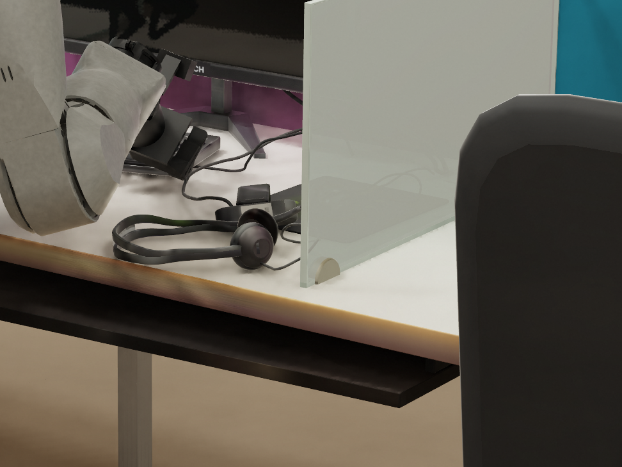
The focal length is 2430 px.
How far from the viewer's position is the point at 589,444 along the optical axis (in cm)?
209.9

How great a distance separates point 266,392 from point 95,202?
2137 millimetres

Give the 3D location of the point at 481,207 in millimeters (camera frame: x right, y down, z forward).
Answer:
(146, -22, 2076)

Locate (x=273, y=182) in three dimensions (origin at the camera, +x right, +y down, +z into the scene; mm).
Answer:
(-45, -61, 2929)

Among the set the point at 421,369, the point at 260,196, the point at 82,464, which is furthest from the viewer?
the point at 82,464

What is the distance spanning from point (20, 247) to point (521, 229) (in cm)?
80.3

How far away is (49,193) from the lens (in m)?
2.271

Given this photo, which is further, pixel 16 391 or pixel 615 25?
pixel 16 391

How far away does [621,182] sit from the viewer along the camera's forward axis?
1.989m

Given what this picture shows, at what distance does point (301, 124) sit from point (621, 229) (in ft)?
3.952

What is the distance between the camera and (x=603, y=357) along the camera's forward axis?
2059 millimetres

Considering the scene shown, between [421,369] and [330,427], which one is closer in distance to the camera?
[421,369]

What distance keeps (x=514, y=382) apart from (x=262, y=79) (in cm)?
101.2

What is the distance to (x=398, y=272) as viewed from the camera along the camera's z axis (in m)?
2.588

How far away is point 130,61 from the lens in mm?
2631

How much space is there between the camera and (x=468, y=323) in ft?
6.991

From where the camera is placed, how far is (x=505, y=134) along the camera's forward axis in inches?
80.30
